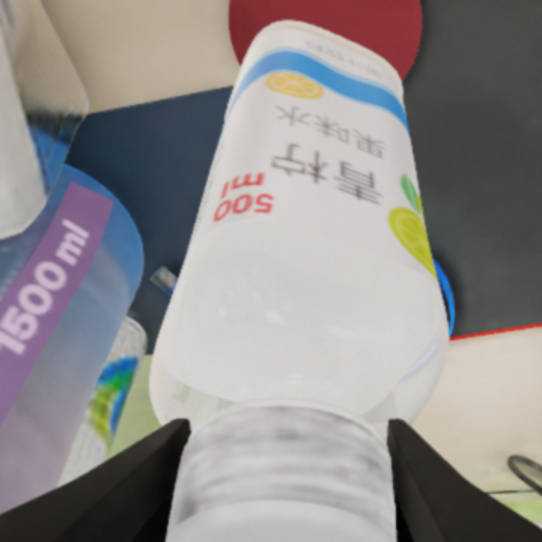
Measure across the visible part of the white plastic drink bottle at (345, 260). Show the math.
Physical size ≈ 5.5 cm
Opposite edges: (197, 215), (440, 289)
Size in the image = √((440 − 197)² + (289 − 215)²) = 254 px
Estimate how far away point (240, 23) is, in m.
0.271
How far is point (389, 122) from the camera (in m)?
0.176
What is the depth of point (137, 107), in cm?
30.2
